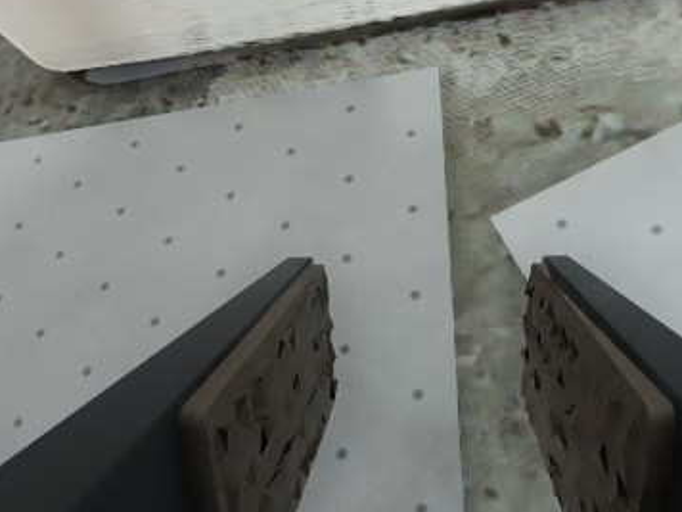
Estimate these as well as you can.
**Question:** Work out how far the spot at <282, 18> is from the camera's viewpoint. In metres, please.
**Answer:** 0.144 m from the camera.

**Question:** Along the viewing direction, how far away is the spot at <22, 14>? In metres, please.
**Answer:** 0.154 m from the camera.

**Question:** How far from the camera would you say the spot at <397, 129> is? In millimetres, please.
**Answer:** That's 130 mm.

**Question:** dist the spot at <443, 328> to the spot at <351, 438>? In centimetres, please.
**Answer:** Just about 2.9 cm.

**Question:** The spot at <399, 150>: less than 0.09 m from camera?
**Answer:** No

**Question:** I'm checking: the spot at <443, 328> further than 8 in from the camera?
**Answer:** No

